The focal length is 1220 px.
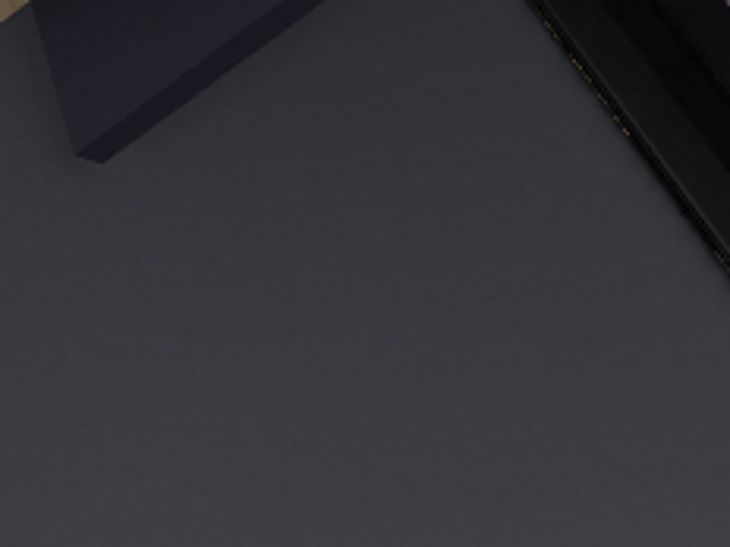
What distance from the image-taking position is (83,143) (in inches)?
10.14

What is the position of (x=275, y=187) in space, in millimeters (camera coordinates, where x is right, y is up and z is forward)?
(-19, 19, 266)

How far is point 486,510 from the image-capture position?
0.812 feet

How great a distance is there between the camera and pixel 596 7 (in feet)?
0.79

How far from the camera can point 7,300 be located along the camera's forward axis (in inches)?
11.14

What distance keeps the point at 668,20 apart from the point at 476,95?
1.68 inches

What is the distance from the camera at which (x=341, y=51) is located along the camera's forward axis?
26.5 centimetres

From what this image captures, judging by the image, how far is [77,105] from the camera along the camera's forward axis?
0.849 ft

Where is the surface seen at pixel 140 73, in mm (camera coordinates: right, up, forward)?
(-47, 42, 255)

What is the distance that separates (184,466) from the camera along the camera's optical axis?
0.27m

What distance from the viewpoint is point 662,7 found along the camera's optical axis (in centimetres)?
23.8

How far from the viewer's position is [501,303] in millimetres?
250

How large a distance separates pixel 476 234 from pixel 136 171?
3.12 inches

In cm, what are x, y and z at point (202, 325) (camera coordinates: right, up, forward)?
(-3.5, -1.1, 26.9)
